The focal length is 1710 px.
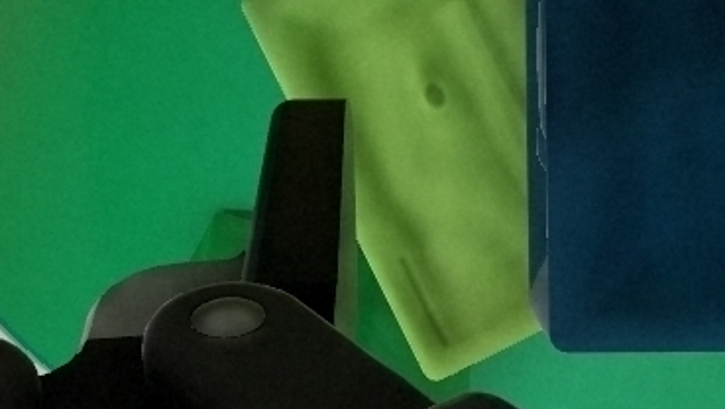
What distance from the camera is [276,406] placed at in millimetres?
106

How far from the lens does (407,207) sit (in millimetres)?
212

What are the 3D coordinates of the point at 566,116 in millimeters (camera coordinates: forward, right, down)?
(155, 19, -8)

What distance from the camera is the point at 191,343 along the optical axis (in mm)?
113

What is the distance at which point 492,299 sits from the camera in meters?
0.211

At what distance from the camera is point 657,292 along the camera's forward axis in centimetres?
15.5

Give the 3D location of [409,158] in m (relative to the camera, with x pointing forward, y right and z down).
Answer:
(0.212, 0.006, -0.006)

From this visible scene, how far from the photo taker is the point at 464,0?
0.211 metres

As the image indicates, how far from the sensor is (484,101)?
8.34 inches

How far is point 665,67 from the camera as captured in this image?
157mm

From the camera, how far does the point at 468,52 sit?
0.695 feet

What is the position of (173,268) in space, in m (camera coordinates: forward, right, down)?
(0.133, -0.015, 0.005)
